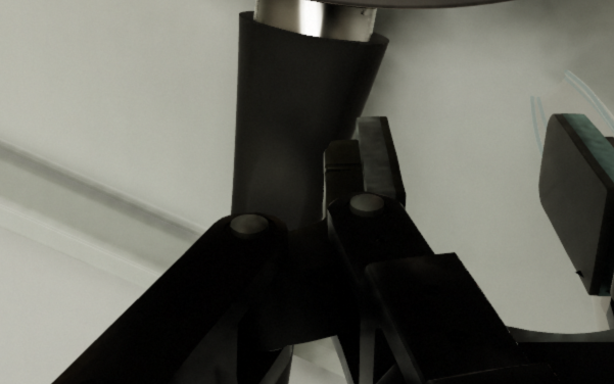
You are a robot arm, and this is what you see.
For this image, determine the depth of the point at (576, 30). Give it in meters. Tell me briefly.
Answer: Depth: 0.264 m.
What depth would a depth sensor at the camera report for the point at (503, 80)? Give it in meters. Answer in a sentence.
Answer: It's roughly 0.276 m from the lens.
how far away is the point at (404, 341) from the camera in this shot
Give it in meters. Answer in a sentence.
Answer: Its depth is about 0.088 m.
